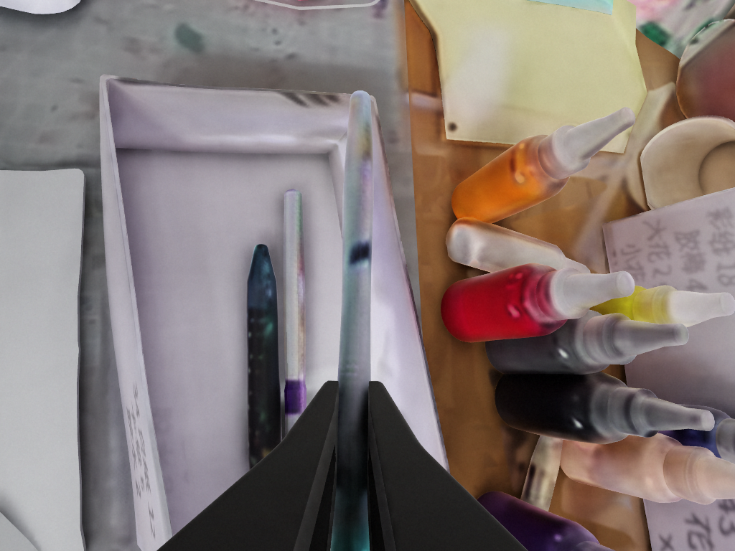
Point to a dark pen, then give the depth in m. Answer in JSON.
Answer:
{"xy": [257, 280], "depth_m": 0.210}

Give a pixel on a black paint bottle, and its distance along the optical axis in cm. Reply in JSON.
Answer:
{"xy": [541, 398], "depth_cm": 23.1}

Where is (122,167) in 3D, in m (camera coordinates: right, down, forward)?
(-0.108, -0.048, 0.209)

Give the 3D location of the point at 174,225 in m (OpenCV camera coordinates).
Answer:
(-0.086, -0.022, 0.212)

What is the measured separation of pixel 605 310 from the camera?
241 mm

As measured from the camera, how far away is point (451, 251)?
26.5 centimetres

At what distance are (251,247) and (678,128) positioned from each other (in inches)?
12.04

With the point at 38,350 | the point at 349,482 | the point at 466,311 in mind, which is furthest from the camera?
the point at 466,311

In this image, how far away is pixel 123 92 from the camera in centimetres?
17.0

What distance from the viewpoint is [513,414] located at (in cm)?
25.1

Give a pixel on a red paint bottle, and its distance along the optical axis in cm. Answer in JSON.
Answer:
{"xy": [466, 315], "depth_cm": 24.0}

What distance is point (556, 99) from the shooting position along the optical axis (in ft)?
1.06

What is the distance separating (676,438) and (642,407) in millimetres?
77

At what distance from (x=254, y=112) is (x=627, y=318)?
0.599 feet

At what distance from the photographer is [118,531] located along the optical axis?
18.9cm

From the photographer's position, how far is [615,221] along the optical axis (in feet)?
1.02

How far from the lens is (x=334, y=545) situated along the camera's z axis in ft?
0.35

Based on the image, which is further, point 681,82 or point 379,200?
point 681,82

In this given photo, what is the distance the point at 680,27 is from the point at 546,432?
1.183ft

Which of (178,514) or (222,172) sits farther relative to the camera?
(222,172)
